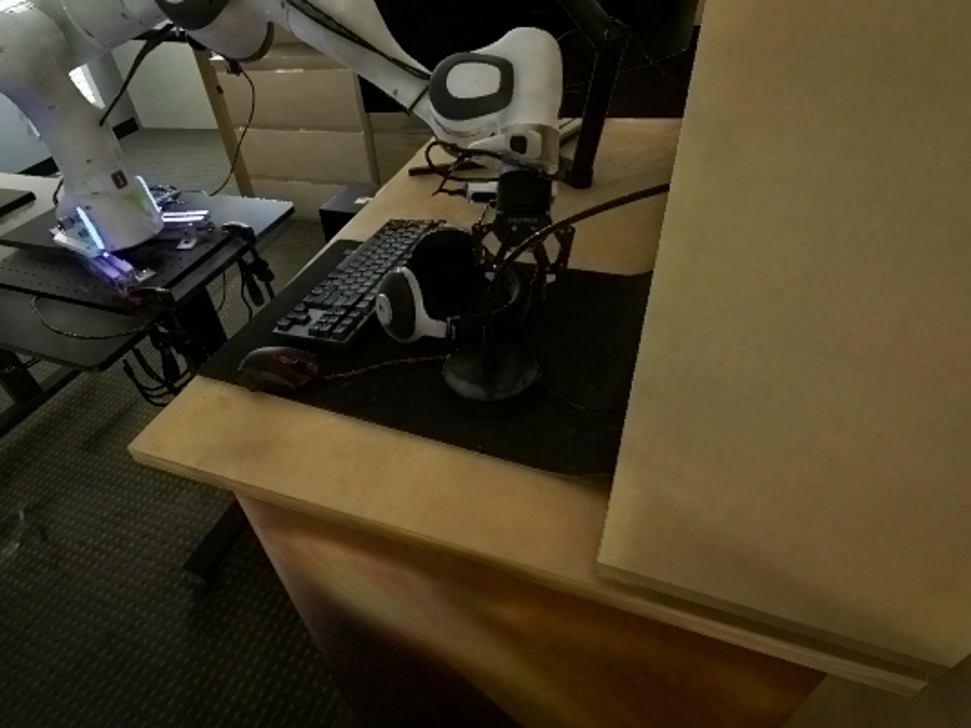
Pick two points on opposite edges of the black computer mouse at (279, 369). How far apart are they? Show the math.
Actual span ≈ 11.1 cm
Endpoints: (237, 369), (319, 369)
Span in the image = 319 - 237 = 82 px
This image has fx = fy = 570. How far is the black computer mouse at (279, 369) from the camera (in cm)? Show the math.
Depth = focal length · actual span / span in the image = 570 · 11.1 / 82 = 77.2 cm
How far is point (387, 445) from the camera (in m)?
0.66
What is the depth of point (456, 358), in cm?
72.8
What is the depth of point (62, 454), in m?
1.83
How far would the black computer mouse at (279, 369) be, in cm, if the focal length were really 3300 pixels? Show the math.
Depth = focal length · actual span / span in the image = 3300 · 11.1 / 82 = 446.7 cm
